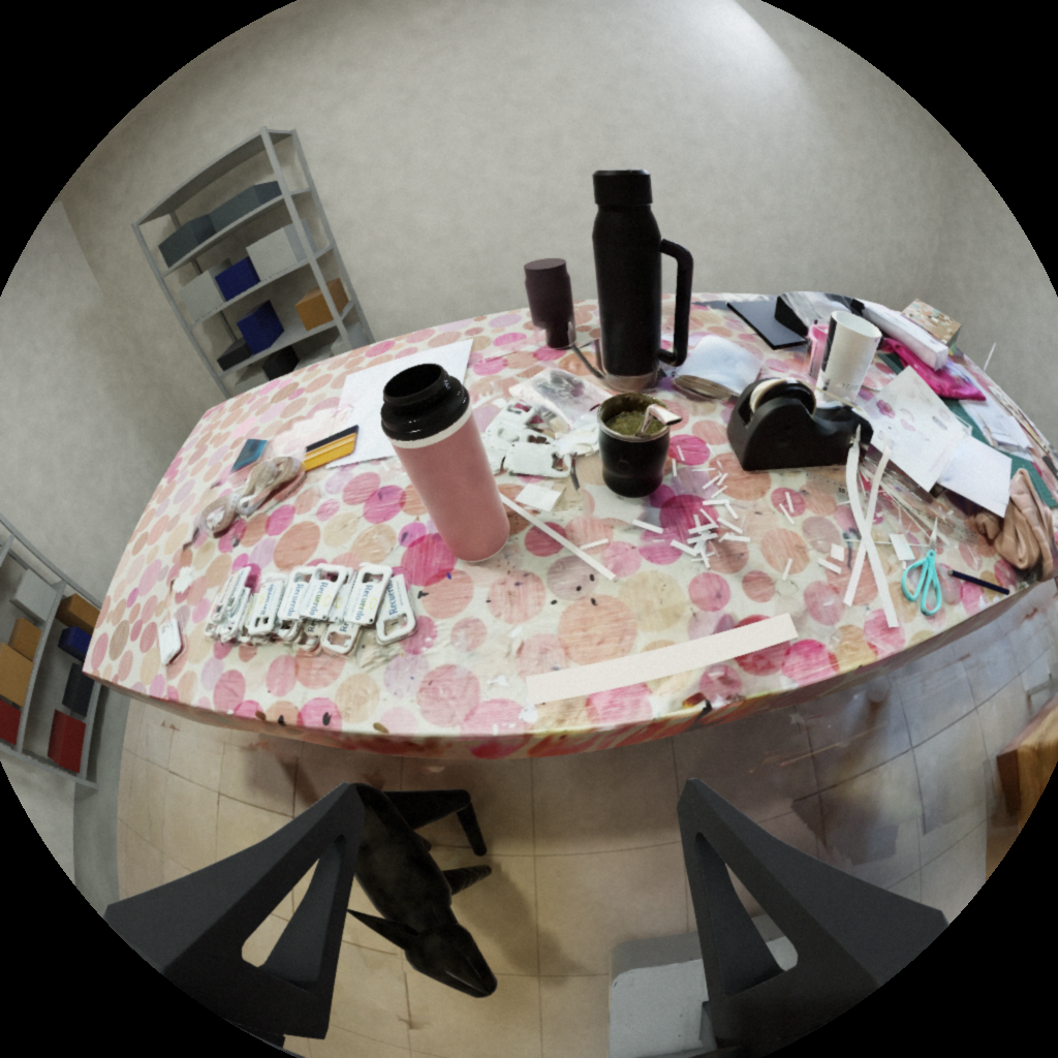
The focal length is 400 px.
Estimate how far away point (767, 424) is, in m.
0.386
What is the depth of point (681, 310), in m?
0.434
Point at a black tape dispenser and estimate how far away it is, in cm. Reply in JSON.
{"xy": [795, 428], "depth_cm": 38.5}
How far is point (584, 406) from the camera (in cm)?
54.0
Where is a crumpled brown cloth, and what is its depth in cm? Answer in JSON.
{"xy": [978, 523], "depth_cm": 29.9}
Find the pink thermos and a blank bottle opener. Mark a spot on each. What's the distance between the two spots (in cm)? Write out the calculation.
Pink thermos: at (439, 430), depth ≈ 28.7 cm
Blank bottle opener: at (528, 461), depth ≈ 49.3 cm
Difference across the image ≈ 6.7 cm
Depth difference = 49.3 - 28.7 = 20.6 cm
Total distance = √(difference across the image² + depth difference²) = √(6.7² + 20.6²) = 21.7 cm
